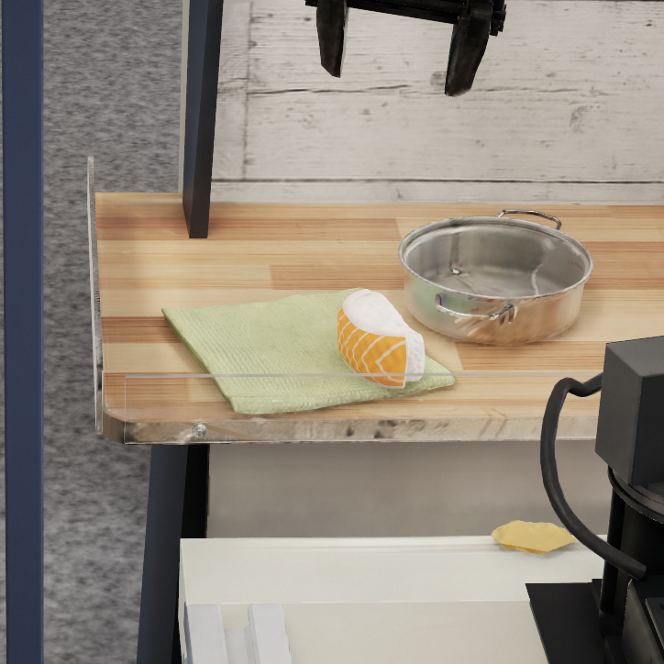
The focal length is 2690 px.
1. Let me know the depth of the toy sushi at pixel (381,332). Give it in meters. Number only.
1.25
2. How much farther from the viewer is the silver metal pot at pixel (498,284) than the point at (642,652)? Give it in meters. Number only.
0.37
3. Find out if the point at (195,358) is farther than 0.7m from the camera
yes
